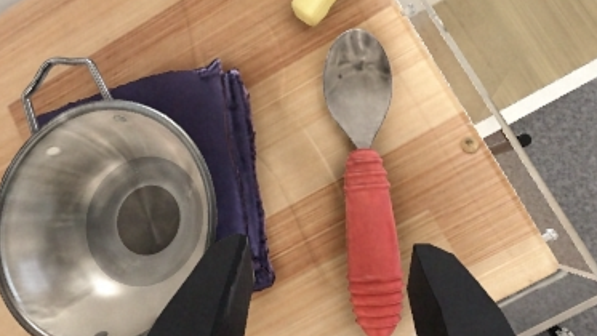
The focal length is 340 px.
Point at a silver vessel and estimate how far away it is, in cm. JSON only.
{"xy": [141, 199], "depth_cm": 16.0}
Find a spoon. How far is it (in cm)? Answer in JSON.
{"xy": [362, 79], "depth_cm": 15.9}
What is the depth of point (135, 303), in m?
0.148
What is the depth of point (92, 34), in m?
0.180
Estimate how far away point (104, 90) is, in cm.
13.7
